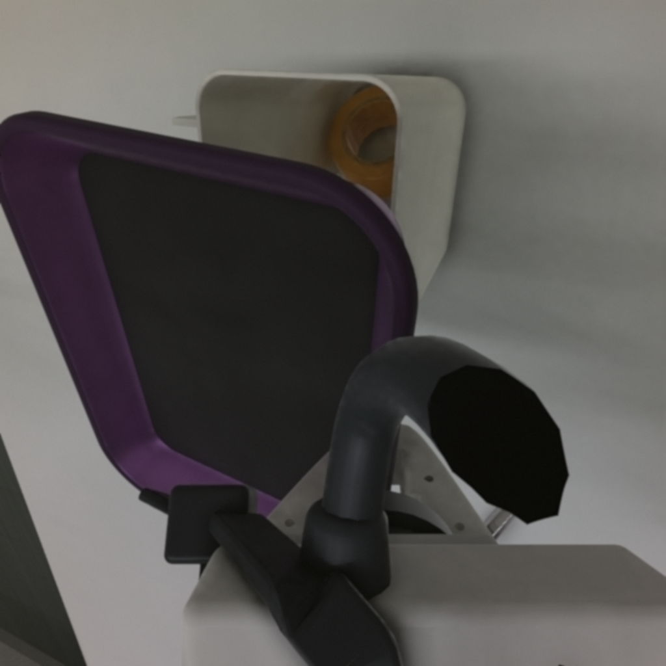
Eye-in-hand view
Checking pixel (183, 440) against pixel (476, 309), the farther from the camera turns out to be pixel (476, 309).
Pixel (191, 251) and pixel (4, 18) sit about 293 mm from each other.
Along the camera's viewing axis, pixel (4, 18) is 287 mm out.
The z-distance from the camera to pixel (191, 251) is 100 mm.
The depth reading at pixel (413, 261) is 168 mm.
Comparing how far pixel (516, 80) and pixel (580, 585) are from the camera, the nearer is pixel (580, 585).
